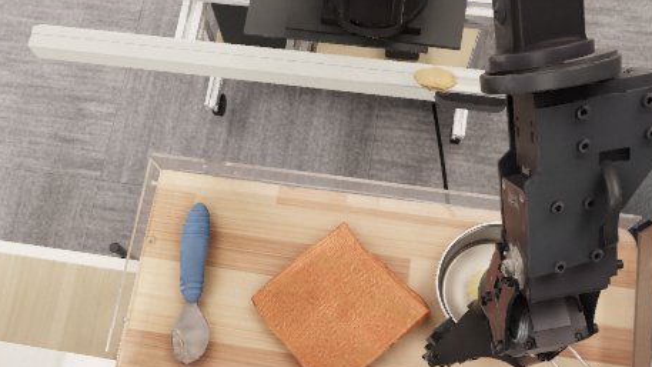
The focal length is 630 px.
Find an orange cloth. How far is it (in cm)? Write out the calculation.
Pixel: (323, 326)
Endpoints: (299, 257), (380, 355)
Span in the image = √((380 - 299)² + (355 - 257)²) = 127 px
Real span ≈ 9.9 cm
Depth = focal length · real span / span in the image = 630 · 9.9 / 127 = 49.1 cm
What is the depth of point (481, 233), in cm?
47.8
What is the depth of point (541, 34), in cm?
21.7
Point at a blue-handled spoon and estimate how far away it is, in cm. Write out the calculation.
Pixel: (194, 232)
Endpoints: (190, 362), (192, 207)
Span in the image = √((192 - 190)² + (362 - 207)²) = 155 px
Real span ≈ 12.4 cm
Depth = focal length · real span / span in the image = 630 · 12.4 / 155 = 50.4 cm
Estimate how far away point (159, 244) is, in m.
0.515
